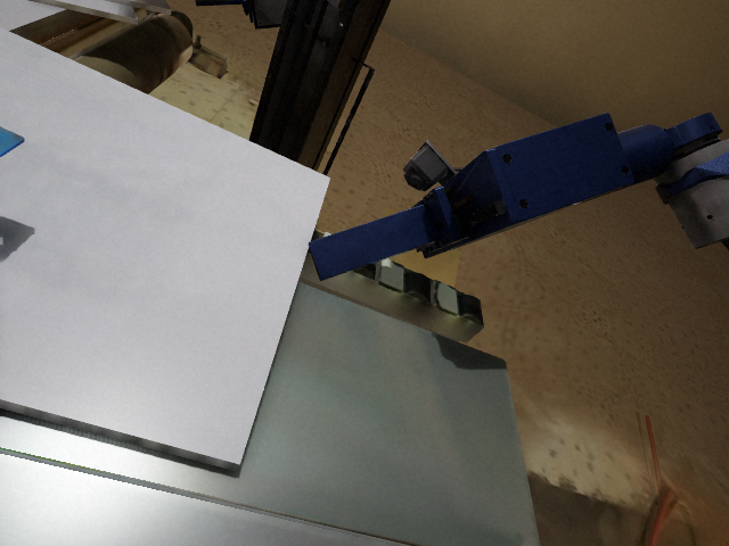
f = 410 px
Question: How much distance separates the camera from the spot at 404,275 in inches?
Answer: ~13.1 in

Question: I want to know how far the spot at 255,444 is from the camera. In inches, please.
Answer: ~7.6 in

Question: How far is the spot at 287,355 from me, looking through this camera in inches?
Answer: ~9.0 in

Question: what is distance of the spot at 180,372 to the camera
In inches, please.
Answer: ~7.4 in

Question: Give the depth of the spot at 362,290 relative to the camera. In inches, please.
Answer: ~12.5 in

